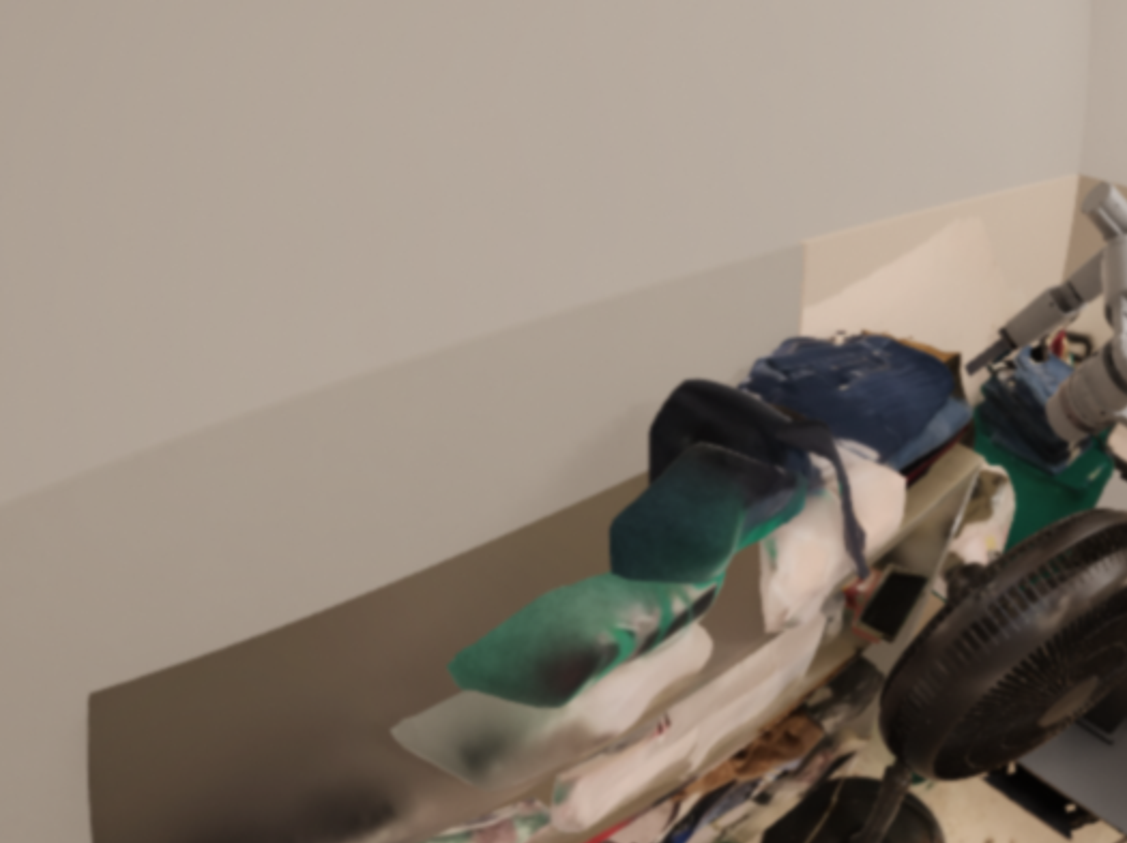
Q: Could you estimate how far the jeans near (879, 376) is from the camera? Roughly is fine. Answer in a sentence.
A: The jeans near (879, 376) has a depth from the camera of 83 cm.
Q: What's the real length of the dark cloth near (752, 494), longest dimension? Roughly is fine. Answer in a sentence.
A: The estimate for the length of the dark cloth near (752, 494) is 18 cm.
Q: Confirm or deny: the dark cloth near (752, 494) is wider than 20 cm. (yes/no)
A: no
Q: I'd like the distance from the camera to the dark cloth near (752, 494). Roughly is fine. Answer in a sentence.
A: The range from the camera to the dark cloth near (752, 494) is 56 cm.
